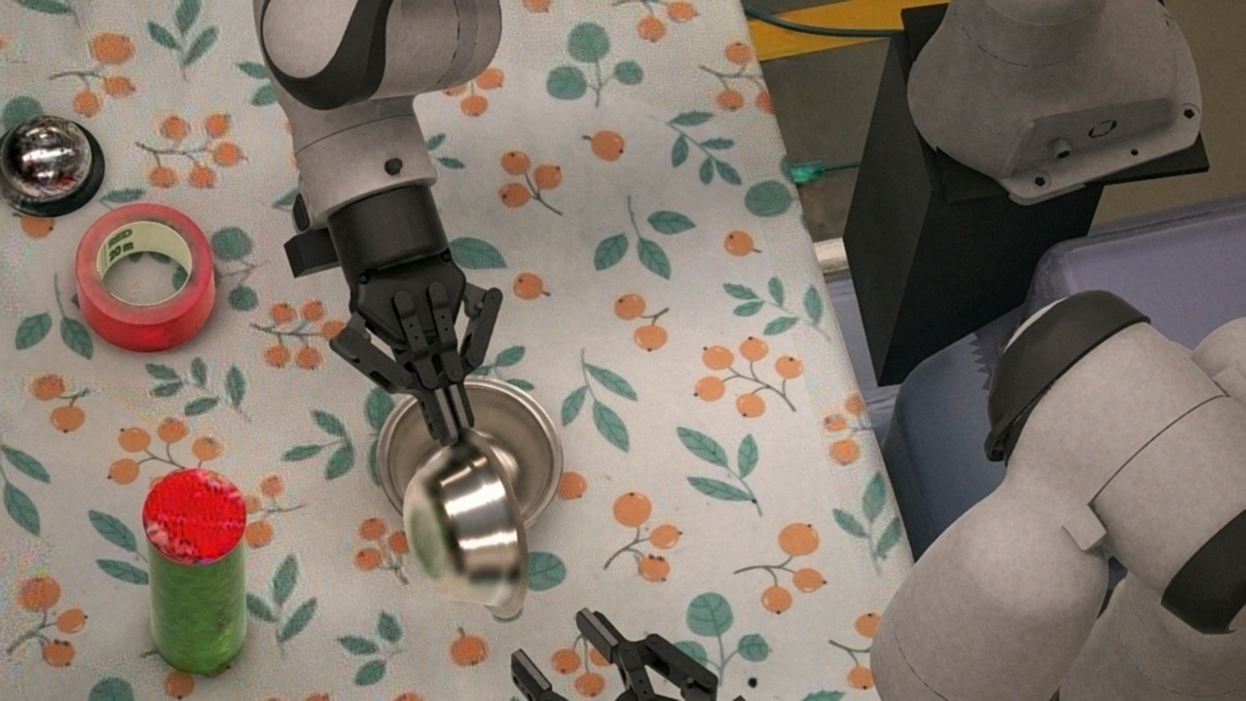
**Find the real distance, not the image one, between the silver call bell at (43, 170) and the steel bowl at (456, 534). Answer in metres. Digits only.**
0.50

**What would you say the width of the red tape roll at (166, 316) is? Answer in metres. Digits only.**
0.10

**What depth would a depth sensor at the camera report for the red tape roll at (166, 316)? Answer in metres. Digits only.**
3.18

